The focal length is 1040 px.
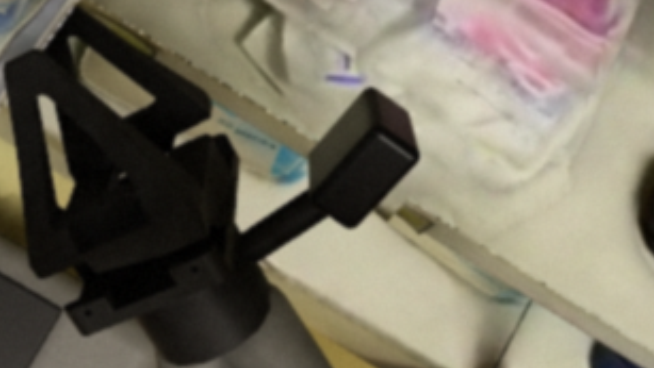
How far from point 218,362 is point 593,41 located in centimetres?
33.8

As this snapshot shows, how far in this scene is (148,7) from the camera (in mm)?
673

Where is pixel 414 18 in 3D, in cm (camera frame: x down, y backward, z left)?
(-9.9, -63.4, -5.1)

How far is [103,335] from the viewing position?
1.201 m

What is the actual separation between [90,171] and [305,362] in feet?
0.404

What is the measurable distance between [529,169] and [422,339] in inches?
21.80

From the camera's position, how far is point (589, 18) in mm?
649

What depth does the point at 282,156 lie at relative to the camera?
111.8 centimetres

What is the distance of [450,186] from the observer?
0.708m

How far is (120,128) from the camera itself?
1.180 ft

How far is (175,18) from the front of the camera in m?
0.678

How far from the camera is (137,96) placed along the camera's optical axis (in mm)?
1119

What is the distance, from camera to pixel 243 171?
46.56 inches

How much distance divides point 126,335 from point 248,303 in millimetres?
827

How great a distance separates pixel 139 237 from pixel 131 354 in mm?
877

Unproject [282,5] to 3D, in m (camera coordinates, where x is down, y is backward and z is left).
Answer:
(-0.115, -0.670, 0.029)

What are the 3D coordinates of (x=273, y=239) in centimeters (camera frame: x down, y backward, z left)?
(2.2, -41.8, 2.2)

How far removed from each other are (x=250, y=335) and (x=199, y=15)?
12.50 inches
